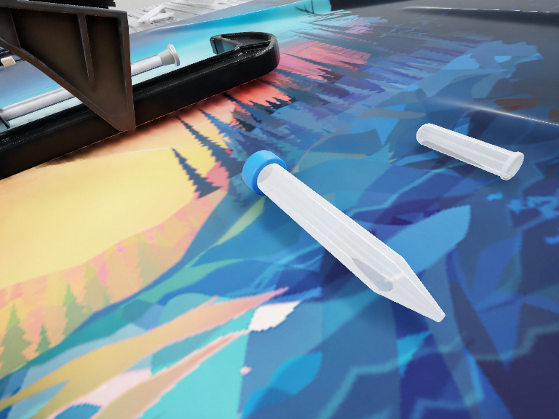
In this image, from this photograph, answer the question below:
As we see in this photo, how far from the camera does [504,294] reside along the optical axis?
11.4 centimetres

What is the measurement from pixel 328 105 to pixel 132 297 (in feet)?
0.622

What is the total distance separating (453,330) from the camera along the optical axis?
107 mm

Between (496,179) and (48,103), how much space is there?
377mm

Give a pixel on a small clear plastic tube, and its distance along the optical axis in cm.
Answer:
(432, 134), 17.8 cm

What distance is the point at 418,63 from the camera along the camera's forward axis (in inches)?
11.09

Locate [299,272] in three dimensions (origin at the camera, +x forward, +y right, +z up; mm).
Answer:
(134, 8, -26)

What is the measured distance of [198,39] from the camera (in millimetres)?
470

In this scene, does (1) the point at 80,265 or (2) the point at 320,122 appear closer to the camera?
(1) the point at 80,265

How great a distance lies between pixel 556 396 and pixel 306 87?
0.826 feet

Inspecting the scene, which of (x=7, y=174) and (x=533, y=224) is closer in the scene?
(x=533, y=224)

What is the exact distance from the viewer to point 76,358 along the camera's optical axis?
0.120 meters

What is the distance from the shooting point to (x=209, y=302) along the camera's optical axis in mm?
129

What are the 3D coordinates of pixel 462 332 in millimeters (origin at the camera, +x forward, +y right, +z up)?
(106, 61, -41)

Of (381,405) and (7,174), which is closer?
(381,405)

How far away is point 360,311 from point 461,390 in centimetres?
3.7

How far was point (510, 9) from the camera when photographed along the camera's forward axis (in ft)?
1.181

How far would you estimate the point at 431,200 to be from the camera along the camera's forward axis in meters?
0.154
